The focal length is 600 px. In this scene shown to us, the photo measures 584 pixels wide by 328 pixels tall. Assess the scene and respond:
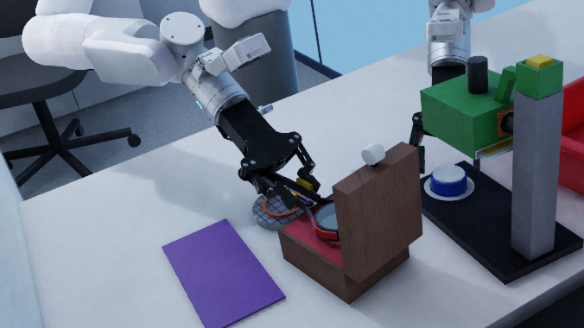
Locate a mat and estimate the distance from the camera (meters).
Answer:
[222,277], 0.715 meters

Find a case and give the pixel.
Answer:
[372,242]

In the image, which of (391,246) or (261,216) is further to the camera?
(261,216)

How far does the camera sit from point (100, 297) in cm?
72.5

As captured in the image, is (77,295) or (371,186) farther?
(77,295)

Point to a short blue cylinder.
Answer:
(442, 175)

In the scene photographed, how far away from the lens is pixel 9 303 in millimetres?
547

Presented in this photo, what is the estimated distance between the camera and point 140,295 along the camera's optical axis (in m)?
0.717

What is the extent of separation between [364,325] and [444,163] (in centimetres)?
30.8

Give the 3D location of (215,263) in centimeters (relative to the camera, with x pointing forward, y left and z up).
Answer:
(73.8, 9.4, -12.2)

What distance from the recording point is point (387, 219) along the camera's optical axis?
0.606 metres

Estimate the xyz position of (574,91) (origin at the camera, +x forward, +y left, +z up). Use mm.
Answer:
(829, -382, 99)

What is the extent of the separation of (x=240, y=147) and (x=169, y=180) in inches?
8.78

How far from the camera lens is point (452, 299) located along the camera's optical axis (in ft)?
2.097

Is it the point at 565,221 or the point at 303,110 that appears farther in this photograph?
the point at 303,110

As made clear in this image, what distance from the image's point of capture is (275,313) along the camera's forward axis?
0.659 m

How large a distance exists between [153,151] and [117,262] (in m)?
0.281

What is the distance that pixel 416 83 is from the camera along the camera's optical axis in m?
1.065

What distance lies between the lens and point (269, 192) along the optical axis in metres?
0.708

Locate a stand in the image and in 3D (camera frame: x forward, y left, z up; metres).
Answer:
[517, 242], at (0.659, -0.240, -0.084)

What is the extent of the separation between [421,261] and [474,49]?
59.3 centimetres
